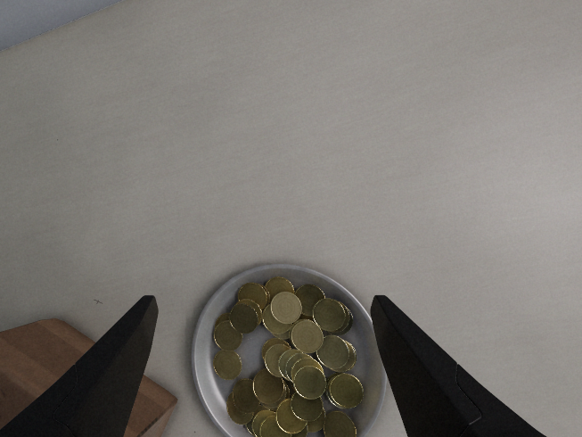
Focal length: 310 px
Depth to the light grey plate at (217, 391), please. I need it in inches.

14

Depth to the gold coin at (283, 411), please. I need it in inches.

13

Depth to the spot at pixel (490, 263), please. I need it in inches.

13

